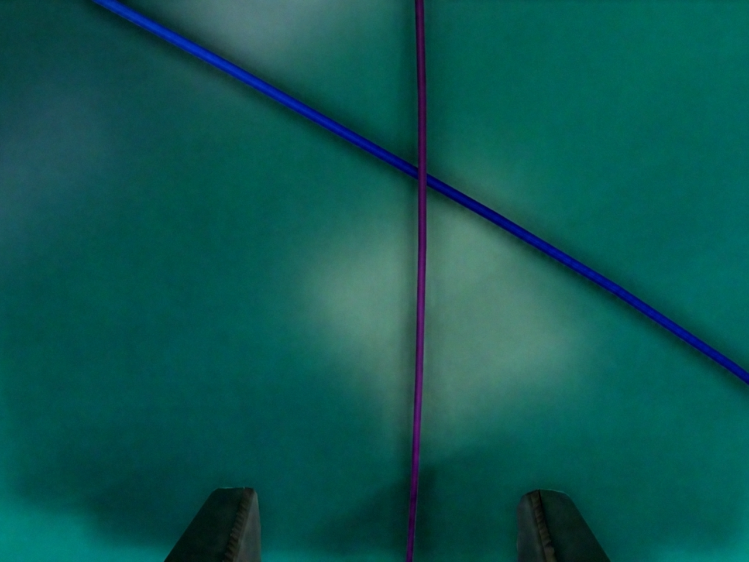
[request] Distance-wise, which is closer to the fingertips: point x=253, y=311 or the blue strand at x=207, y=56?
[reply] point x=253, y=311
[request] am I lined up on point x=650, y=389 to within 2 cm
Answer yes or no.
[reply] no
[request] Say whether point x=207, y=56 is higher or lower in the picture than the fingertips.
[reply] higher
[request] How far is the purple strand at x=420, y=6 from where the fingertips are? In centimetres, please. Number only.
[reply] 5.9
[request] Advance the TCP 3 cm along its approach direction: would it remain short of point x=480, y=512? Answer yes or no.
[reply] no
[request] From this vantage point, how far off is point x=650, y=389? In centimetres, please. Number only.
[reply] 11.5
